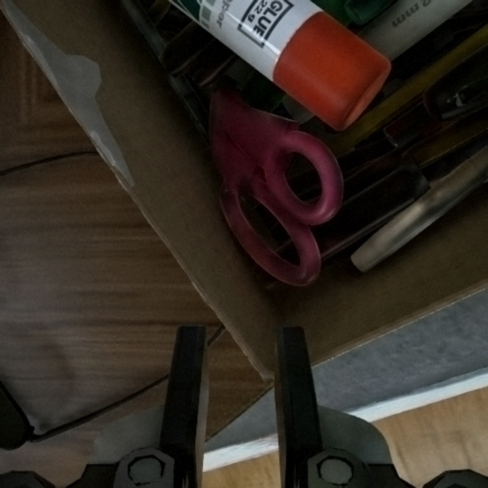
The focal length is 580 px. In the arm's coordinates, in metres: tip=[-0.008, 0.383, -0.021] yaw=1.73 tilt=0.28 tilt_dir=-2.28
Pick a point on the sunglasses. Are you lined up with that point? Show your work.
Sunglasses: pixel (10, 437)
Where the gripper would land: (277, 272)
Gap right in the picture ≈ -0.147 m
Gap up in the picture ≈ -0.115 m
Picture right, in the arm's axes = (cos(yaw), sin(yaw)) = (cos(1.73), sin(1.73)) = (-0.159, 0.987)
Picture up, in the arm's axes = (-sin(yaw), cos(yaw)) = (-0.987, -0.159)
Move = gap right × picture right + gap up × picture up = -0.147 × (-0.159, 0.987) + (-0.115) × (-0.987, -0.159) = (0.137, -0.127) m
Target = tip + move = (-0.008, 0.383) + (0.137, -0.127) = (0.129, 0.256) m
Length of the move = √(0.137² + (-0.127)²) = 0.187 m
Lined up (within 0.02 m)? 0.187 ≥ 0.02, so no
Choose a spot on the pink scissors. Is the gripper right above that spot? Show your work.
Pink scissors: pixel (239, 141)
Where the gripper would land: (277, 272)
Gap right in the picture ≈ -0.015 m
Gap up in the picture ≈ 0.044 m
Picture right, in the arm's axes = (cos(yaw), sin(yaw)) = (cos(1.73), sin(1.73)) = (-0.159, 0.987)
Picture up, in the arm's axes = (-sin(yaw), cos(yaw)) = (-0.987, -0.159)
Move = gap right × picture right + gap up × picture up = -0.015 × (-0.159, 0.987) + 0.044 × (-0.987, -0.159) = (-0.041, -0.022) m
Target = tip + move = (-0.008, 0.383) + (-0.041, -0.022) = (-0.049, 0.361) m
Length of the move = √((-0.041)² + (-0.022)²) = 0.047 m
Lined up (within 0.02 m)? 0.047 ≥ 0.02, so no
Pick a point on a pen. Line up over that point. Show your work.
Pen: pixel (439, 205)
Where the gripper would land: (277, 272)
Gap right in the picture ≈ 0.052 m
Gap up in the picture ≈ 0.026 m
Picture right, in the arm's axes = (cos(yaw), sin(yaw)) = (cos(1.73), sin(1.73)) = (-0.159, 0.987)
Picture up, in the arm's axes = (-sin(yaw), cos(yaw)) = (-0.987, -0.159)
Move = gap right × picture right + gap up × picture up = 0.052 × (-0.159, 0.987) + 0.026 × (-0.987, -0.159) = (-0.034, 0.047) m
Target = tip + move = (-0.008, 0.383) + (-0.034, 0.047) = (-0.042, 0.430) m
Length of the move = √((-0.034)² + 0.047²) = 0.058 m
Lined up to begin with (within 0.02 m)? 0.058 ≥ 0.02, so no
